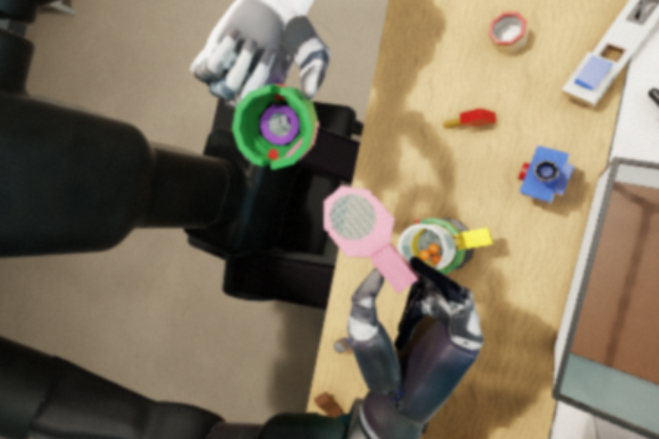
> How wide should I open the fingers to get around the green dome-shaped cover? Use centimeters.
6.2 centimeters.
> Which is farther out, the green dome-shaped cover or the air pump?
The air pump.
> Give me the range from the camera to the transparent tube. Use centimeters.
38.0 centimeters.
> If I'm looking through this camera, how far away is the pink screen at (361,209)? Use centimeters.
32.4 centimeters.
